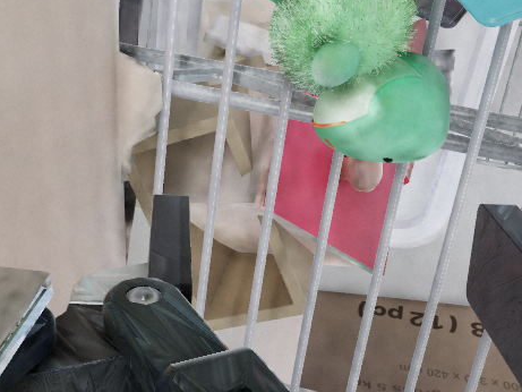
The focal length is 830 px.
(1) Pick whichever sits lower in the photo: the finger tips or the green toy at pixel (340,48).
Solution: The finger tips.
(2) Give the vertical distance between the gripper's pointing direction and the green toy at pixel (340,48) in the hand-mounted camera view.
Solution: 0.026m up.
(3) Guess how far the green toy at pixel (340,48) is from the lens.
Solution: About 0.218m.
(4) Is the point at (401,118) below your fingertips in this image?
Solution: No.
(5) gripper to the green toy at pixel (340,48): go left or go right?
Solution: Right.
